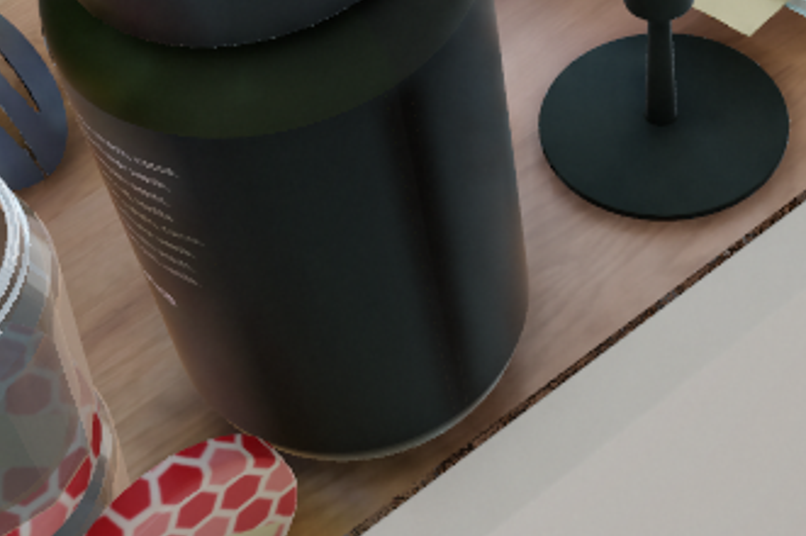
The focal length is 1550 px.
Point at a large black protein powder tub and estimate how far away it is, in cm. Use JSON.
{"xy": [383, 203], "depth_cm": 43.2}
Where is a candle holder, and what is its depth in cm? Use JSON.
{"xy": [617, 101], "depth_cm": 61.8}
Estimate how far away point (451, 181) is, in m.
0.446
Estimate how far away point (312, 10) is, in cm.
39.1
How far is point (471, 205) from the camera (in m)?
0.461
